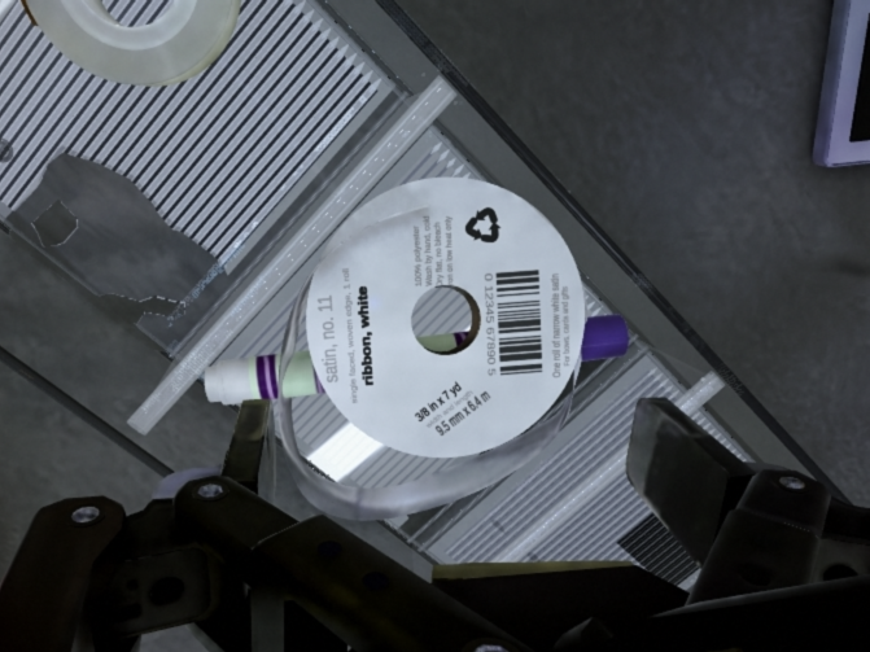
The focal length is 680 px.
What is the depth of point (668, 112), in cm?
21.3
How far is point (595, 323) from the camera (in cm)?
22.2
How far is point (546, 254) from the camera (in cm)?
19.8
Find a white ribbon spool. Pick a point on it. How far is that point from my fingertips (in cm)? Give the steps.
Where the fingertips would meet: pixel (447, 413), depth ≈ 17.4 cm
White ribbon spool: pixel (453, 226), depth ≈ 19.7 cm
Forward = object depth - fingertip depth = 19.7 - 17.4 = 2.3 cm
Right of the fingertips ≈ 0.4 cm
Down from the fingertips ≈ -5.2 cm
Straight-line distance = √(forward² + right² + down²) = √(2.3² + 0.4² + (-5.2)²) = 5.7 cm
